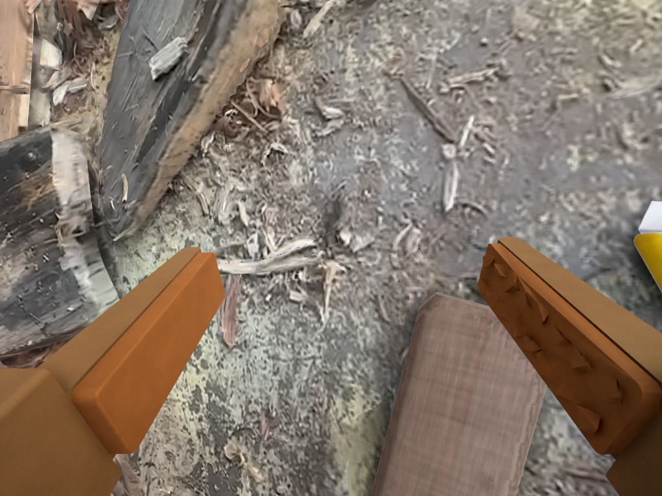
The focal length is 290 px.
i need the depth for pixel <19, 438>
A) 2.7 cm
B) 1.5 cm
C) 0.8 cm
D) 0.4 cm
A

Under 10 cm from the camera, the wood shavings near <265, 101>?
A) Yes
B) No
B

Where along the depth axis is pixel <25, 253>, counting from the camera?
A) 61.4 cm
B) 33.0 cm
C) 17.8 cm
D) 114.2 cm
C

Please report the distance between the lens and pixel <34, 108>.
A) 36.1 cm
B) 14.9 cm
C) 23.2 cm
D) 56.1 cm
C

Distance of pixel <367, 408> from camera < 10 cm?
A) No
B) Yes
A

